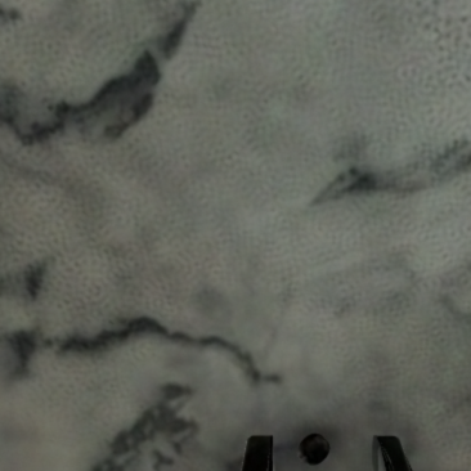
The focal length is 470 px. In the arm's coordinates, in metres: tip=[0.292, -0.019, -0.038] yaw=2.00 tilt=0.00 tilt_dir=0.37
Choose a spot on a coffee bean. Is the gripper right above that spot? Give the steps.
Coffee bean: at (312, 447)
Going straight down, the gripper lands at: (319, 442)
Error right in the picture ≈ -0.002 m
Error up in the picture ≈ -0.001 m
Picture right, in the arm's axes = (cos(yaw), sin(yaw)) = (cos(2.00), sin(2.00)) = (-0.416, 0.909)
Picture up, in the arm's axes = (-sin(yaw), cos(yaw)) = (-0.909, -0.416)
Move = error right × picture right + error up × picture up = -0.002 × (-0.416, 0.909) + (-0.001) × (-0.909, -0.416) = (0.002, -0.001) m
Goal = tip + move = (0.292, -0.019) + (0.002, -0.001) = (0.294, -0.020) m
Length of the move = √(0.002² + (-0.001)²) = 0.002 m
Lined up (within 0.02 m)? 0.002 < 0.02, so yes
